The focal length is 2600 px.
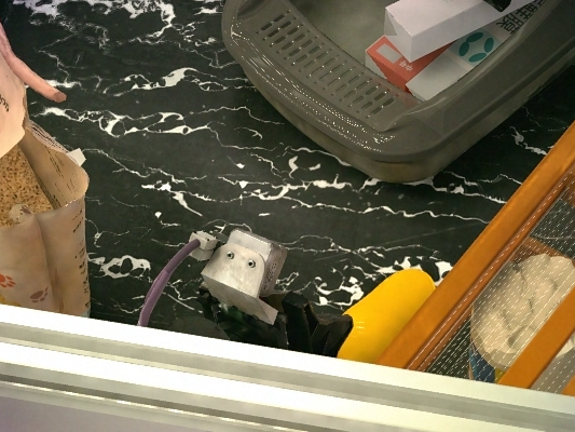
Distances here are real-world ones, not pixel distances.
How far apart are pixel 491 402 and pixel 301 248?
1219mm

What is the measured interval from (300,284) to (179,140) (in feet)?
0.645

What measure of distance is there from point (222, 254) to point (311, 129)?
392 mm

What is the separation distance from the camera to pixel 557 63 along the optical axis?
7.799 feet

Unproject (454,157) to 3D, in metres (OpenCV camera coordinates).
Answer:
(0.151, -0.053, 2.347)

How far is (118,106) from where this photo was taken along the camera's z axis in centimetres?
241.8

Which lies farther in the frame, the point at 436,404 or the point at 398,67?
the point at 398,67

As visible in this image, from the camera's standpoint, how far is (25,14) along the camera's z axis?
2.488 m

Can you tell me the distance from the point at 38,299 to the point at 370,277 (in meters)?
0.310

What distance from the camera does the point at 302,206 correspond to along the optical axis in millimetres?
2343

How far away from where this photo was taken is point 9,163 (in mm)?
2262

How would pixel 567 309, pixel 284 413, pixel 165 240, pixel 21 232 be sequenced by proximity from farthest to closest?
pixel 165 240 → pixel 21 232 → pixel 567 309 → pixel 284 413

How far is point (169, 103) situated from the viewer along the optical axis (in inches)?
95.22

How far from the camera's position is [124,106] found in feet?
7.933

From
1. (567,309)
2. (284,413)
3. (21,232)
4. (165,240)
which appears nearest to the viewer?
(284,413)

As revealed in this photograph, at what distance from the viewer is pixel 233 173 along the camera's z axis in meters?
2.368

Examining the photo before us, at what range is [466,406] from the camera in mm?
1107

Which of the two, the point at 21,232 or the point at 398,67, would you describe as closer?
the point at 21,232

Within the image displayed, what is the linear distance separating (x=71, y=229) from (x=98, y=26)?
39.8cm

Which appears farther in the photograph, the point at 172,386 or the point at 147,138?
the point at 147,138

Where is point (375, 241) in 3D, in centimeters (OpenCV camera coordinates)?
(7.9, 2.3, 231.8)

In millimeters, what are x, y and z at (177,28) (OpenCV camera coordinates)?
(-105, -178, 2472)

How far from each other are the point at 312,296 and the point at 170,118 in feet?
0.788
